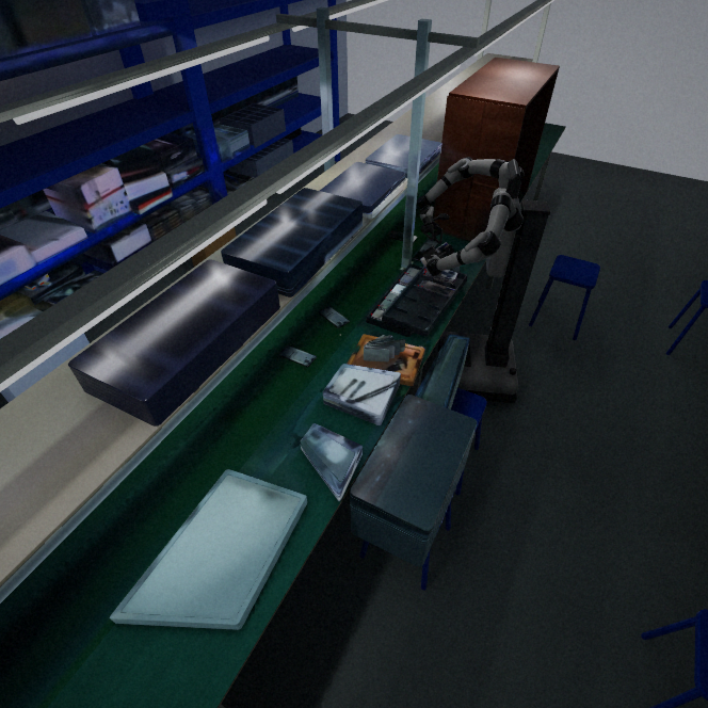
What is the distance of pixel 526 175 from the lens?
330.8 centimetres

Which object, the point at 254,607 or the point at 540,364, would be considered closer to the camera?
the point at 254,607

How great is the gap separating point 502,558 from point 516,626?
0.30 meters

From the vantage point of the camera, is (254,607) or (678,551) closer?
(254,607)

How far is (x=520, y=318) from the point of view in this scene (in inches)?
139.46

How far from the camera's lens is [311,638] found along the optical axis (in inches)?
80.33

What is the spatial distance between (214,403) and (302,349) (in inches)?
18.55

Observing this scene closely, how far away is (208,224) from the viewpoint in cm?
88.7

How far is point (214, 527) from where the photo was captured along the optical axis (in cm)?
157.5

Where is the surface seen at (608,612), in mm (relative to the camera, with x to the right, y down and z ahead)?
(1139, 1158, 2087)

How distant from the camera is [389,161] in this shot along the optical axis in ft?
7.97

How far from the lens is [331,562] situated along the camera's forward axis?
226.8 centimetres

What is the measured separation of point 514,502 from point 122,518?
1.85 m

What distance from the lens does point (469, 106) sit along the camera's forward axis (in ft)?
7.99

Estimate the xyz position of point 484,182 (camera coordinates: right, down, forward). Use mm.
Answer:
(733, -961, 2646)

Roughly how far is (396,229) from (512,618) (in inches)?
87.36

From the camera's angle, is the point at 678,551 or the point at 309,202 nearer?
the point at 309,202
